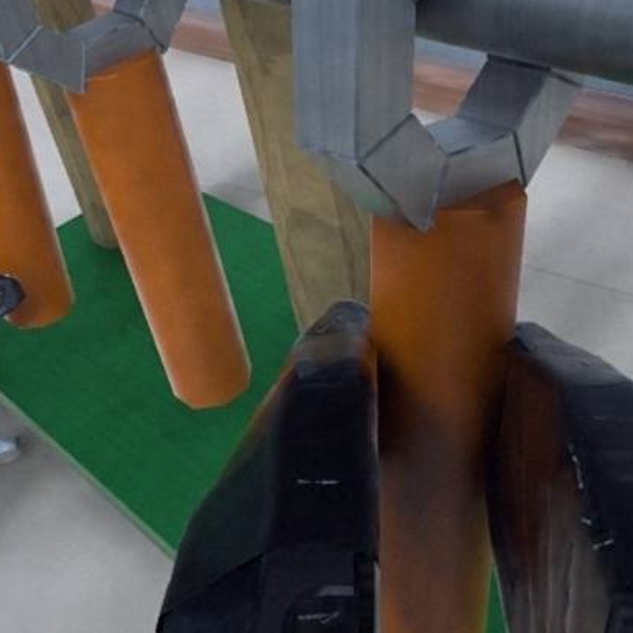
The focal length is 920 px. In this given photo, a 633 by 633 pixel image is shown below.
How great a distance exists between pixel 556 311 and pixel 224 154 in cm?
17.4

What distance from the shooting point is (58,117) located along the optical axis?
0.295 metres

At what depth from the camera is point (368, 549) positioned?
0.205 ft

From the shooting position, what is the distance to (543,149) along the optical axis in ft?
0.311

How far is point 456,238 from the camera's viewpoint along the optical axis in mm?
87

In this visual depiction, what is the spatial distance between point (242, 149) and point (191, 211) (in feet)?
0.794

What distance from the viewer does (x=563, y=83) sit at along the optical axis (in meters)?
0.093

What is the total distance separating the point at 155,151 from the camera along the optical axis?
146 millimetres

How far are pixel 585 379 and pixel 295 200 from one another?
0.143 metres

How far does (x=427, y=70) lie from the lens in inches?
15.08

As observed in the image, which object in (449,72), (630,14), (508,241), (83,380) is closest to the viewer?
(630,14)

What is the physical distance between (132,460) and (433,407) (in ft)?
0.529

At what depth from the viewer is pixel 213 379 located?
174 mm

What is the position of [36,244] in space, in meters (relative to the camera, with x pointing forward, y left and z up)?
(0.199, 0.060, 0.016)

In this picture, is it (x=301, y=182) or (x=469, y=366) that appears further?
(x=301, y=182)

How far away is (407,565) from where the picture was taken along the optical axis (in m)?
0.106

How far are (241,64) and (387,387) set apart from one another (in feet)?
0.403

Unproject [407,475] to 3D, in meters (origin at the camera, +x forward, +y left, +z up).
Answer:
(0.101, -0.010, -0.017)

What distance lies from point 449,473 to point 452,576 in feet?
0.048

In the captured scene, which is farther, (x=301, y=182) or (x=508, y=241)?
(x=301, y=182)

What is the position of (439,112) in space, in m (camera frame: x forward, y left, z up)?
(0.383, -0.052, 0.085)

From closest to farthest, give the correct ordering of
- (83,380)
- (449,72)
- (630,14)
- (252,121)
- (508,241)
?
(630,14)
(508,241)
(252,121)
(83,380)
(449,72)

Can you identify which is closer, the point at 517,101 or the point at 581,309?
the point at 517,101
